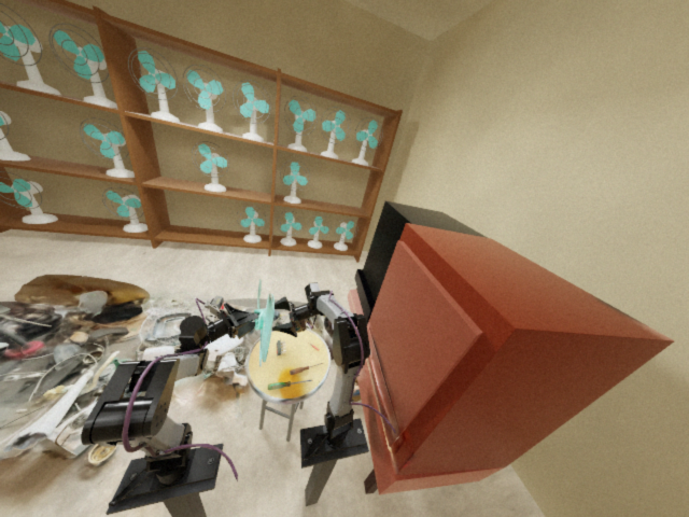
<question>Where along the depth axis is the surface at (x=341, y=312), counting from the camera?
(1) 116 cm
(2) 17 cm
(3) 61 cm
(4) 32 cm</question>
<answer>(3)</answer>
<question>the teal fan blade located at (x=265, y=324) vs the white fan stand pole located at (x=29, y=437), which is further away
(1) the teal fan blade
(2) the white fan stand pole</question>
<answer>(2)</answer>
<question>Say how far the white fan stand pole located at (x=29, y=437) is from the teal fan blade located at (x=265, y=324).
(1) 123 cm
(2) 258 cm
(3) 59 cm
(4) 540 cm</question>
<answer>(1)</answer>
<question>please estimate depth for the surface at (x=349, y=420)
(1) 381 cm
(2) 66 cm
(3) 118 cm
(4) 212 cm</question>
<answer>(2)</answer>
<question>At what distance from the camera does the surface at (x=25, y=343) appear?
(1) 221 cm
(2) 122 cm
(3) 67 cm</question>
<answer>(2)</answer>
